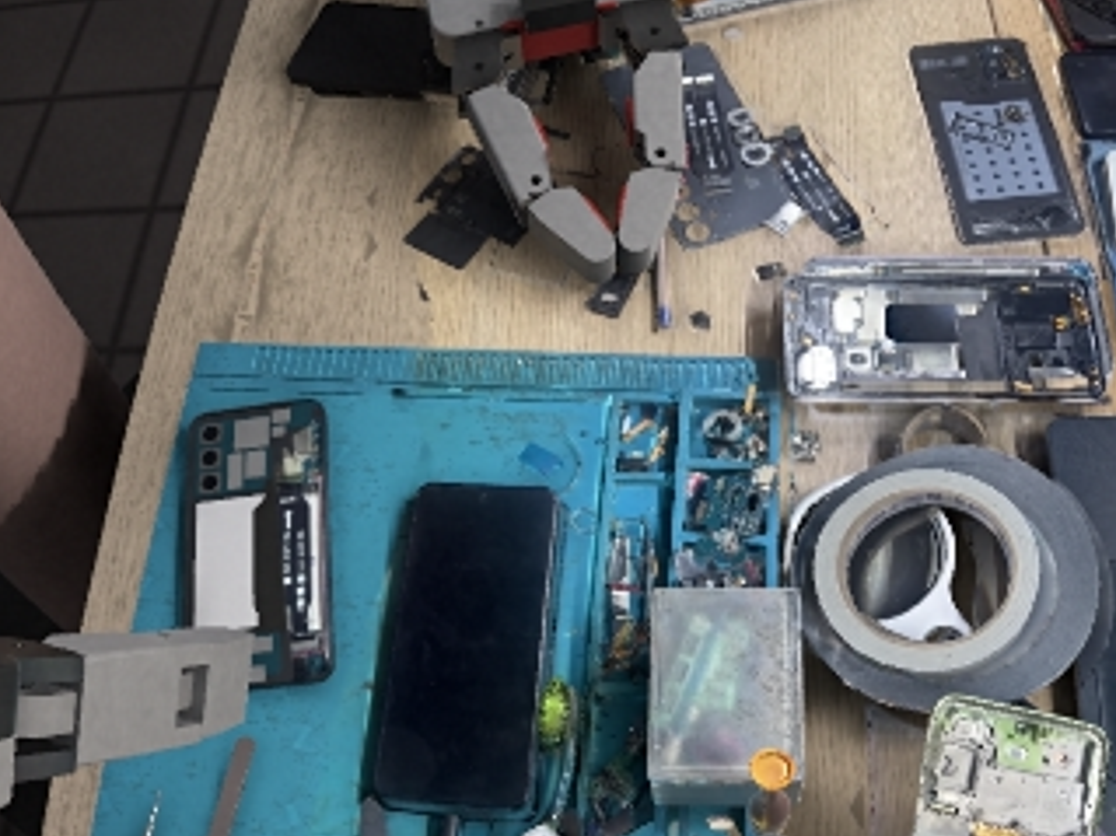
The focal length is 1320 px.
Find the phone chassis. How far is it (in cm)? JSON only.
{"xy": [1037, 306], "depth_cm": 67.1}
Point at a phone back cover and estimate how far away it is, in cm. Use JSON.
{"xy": [981, 197], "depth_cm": 74.1}
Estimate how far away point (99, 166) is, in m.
1.861
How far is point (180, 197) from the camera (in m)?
1.811
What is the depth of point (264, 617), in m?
0.612
